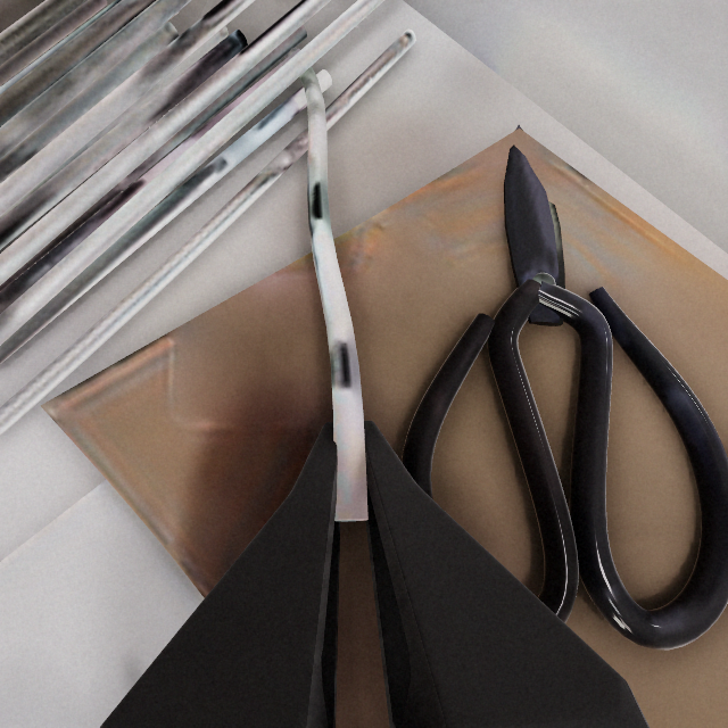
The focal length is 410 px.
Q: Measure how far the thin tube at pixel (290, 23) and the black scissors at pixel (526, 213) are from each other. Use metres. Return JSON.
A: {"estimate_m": 0.112}
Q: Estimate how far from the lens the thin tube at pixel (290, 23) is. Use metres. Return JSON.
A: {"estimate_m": 0.152}
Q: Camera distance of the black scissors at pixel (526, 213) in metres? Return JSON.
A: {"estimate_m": 0.133}
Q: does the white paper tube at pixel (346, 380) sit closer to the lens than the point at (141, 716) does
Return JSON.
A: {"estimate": false}
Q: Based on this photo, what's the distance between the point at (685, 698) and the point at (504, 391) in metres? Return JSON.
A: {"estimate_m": 0.087}
